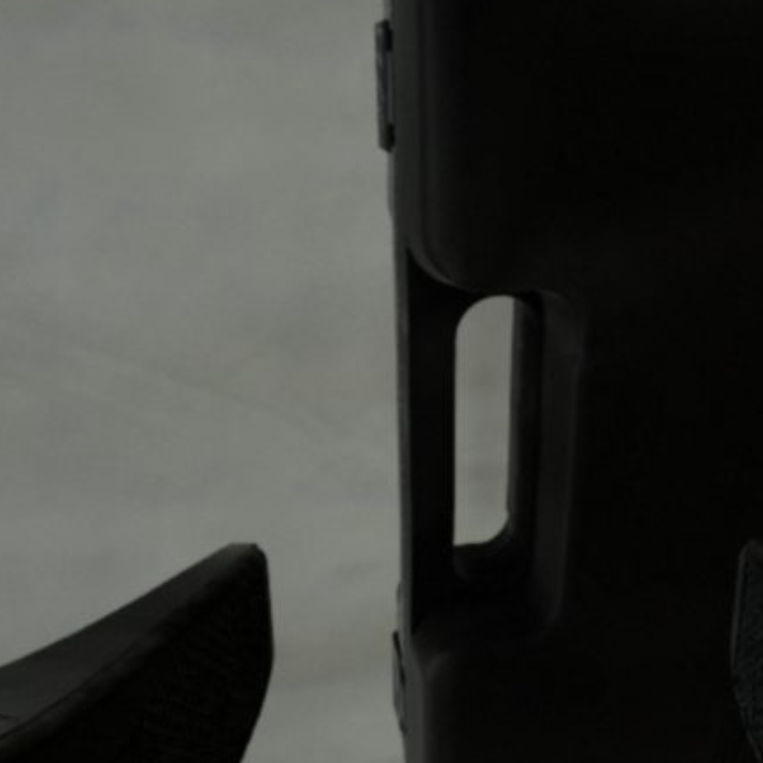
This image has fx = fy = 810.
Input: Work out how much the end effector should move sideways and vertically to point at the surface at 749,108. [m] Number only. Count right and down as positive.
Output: [+0.059, -0.076]
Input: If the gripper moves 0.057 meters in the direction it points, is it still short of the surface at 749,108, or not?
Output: Yes.
